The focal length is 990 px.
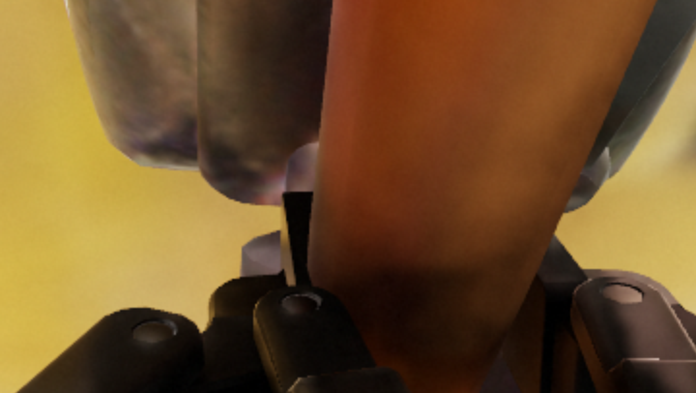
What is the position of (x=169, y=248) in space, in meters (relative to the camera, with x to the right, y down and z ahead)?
(-0.054, 0.016, 0.300)

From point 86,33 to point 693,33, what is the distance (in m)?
0.12

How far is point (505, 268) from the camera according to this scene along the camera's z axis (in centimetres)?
11.6

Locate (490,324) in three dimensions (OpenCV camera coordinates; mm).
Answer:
(18, 16, 128)

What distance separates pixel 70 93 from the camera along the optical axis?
249 millimetres

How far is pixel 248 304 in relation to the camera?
0.449 feet

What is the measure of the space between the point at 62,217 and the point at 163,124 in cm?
9.7

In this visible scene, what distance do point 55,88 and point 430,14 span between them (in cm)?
18.3

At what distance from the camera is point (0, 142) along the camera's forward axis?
0.26 metres

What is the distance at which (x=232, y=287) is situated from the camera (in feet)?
0.46

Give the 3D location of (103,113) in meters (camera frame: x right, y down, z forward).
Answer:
(-0.052, -0.018, 0.209)

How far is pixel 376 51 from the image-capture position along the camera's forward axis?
3.61 inches

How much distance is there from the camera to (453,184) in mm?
100

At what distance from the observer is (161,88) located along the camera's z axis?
19.0 cm

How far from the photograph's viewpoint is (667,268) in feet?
1.09
